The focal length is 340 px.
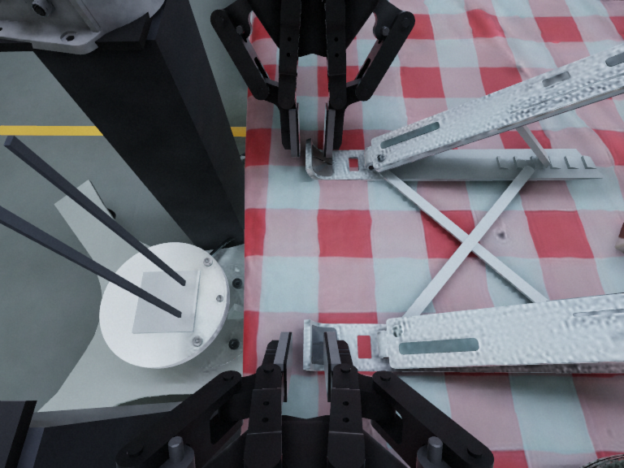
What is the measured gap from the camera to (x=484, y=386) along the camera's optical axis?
215 mm

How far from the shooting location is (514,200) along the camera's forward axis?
0.272m

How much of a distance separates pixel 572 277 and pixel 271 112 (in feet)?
0.893

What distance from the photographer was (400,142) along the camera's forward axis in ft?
0.862

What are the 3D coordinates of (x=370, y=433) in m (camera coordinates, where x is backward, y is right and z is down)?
(-0.203, 0.035, 0.119)

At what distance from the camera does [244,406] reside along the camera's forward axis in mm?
158

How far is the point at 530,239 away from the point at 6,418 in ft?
1.214

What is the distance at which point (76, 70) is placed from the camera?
39.7 cm

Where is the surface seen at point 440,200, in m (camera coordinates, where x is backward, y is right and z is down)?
(-0.274, 0.103, -0.027)

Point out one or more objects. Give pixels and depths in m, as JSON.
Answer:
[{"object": "silver folding laptop stand", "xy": [392, 158], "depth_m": 0.262}]

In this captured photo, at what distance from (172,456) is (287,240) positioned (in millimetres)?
157

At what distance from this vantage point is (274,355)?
0.188 m

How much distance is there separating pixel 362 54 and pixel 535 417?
33.3 centimetres

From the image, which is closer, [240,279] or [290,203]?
[290,203]

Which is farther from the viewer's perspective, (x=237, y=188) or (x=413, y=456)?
(x=237, y=188)

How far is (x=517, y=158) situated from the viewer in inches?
11.12

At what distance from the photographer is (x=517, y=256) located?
0.252 meters
